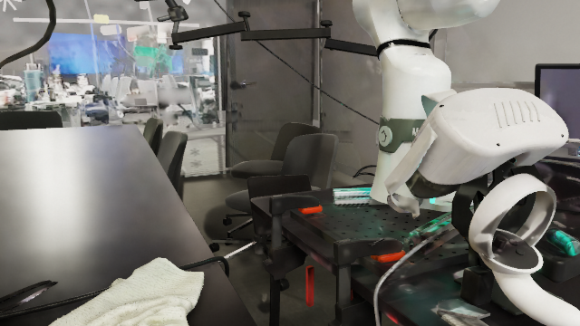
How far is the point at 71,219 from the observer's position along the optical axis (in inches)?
38.58

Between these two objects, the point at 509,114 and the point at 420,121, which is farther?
the point at 420,121

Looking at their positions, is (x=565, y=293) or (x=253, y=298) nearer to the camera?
(x=565, y=293)

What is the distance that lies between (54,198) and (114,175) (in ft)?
0.928

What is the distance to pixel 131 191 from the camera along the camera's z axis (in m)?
1.218

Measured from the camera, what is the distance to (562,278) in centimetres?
53.8

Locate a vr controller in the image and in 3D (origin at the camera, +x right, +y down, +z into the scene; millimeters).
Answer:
(512, 273), at (225, 111, 429)

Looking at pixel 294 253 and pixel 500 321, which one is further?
pixel 294 253

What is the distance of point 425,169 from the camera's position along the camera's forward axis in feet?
1.652

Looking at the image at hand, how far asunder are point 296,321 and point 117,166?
0.995 m

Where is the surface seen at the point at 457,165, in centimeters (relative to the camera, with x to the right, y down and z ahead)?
(18.4, 0.2, 46.9)

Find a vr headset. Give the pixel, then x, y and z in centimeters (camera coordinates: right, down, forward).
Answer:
[447,151], at (17.3, -1.2, 46.8)

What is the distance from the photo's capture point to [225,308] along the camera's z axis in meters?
0.599

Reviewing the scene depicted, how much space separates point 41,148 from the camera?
196.5 centimetres

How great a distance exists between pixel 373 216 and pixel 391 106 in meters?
0.205

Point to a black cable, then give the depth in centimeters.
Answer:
(95,294), 60.7 centimeters

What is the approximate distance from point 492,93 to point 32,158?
1.800 meters

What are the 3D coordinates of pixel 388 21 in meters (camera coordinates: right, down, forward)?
(0.158, -0.227, 0.681)

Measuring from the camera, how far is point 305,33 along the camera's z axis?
1.000 meters

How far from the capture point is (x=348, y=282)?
22.13 inches
